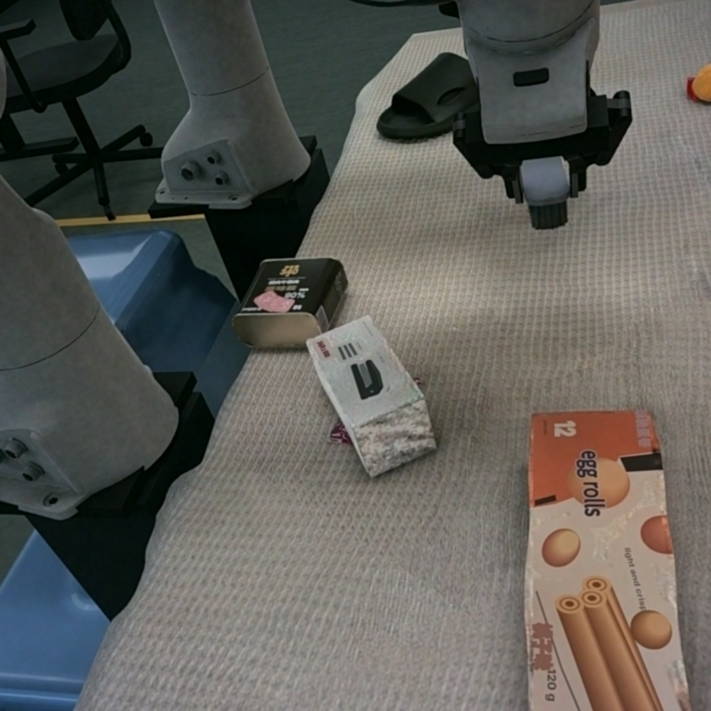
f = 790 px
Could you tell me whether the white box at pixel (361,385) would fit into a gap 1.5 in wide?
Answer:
No
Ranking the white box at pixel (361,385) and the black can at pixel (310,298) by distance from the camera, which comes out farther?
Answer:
black can
